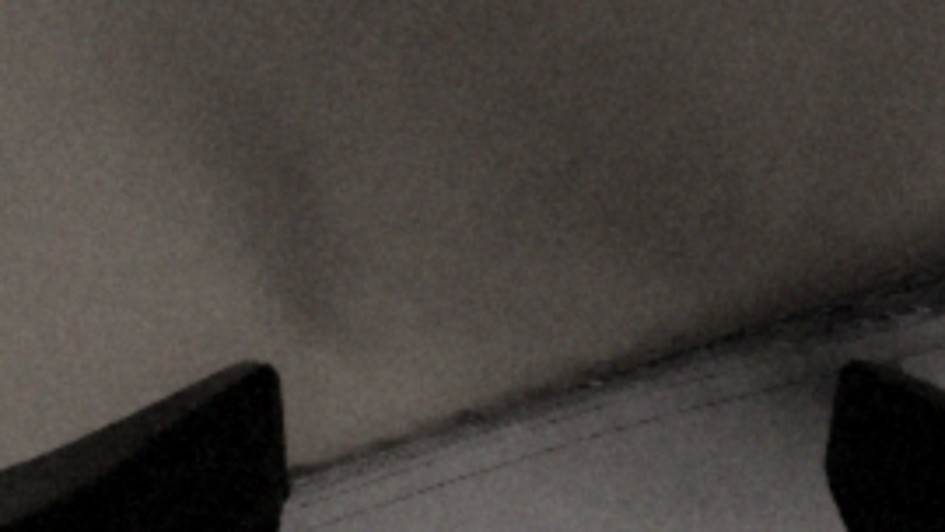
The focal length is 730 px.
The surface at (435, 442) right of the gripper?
Nope

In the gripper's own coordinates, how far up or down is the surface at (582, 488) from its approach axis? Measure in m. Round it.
Down by 0.02 meters

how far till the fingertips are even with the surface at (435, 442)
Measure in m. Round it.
0.02 meters

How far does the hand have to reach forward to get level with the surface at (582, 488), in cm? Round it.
2 centimeters

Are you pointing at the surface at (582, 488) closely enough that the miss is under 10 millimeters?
Nope

